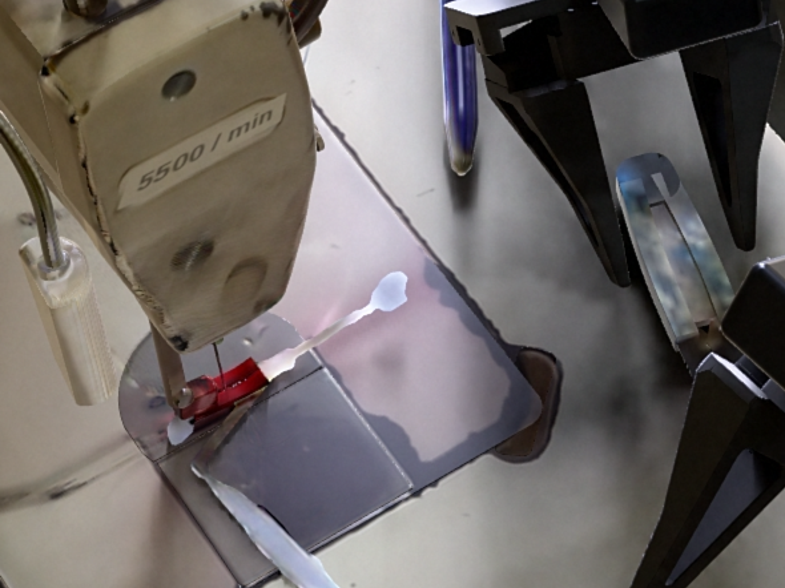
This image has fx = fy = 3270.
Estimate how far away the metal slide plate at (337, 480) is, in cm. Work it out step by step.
Real span ≈ 4.5 cm
Edge pixels: (255, 503), (366, 423)
Apparent span = √((366 − 255)² + (503 − 423)²) = 137 px
Distance from the camera = focal length × real span / apparent span = 3270 × 4.5 / 137 = 107.4 cm
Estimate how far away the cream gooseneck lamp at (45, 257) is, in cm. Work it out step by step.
Real span ≈ 1.6 cm
Edge pixels: (22, 265), (79, 246)
Apparent span = √((79 − 22)² + (265 − 246)²) = 60 px
Distance from the camera = focal length × real span / apparent span = 3270 × 1.6 / 60 = 87.2 cm
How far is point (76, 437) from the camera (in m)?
1.05
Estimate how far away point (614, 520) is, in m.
1.04
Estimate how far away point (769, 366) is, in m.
0.79
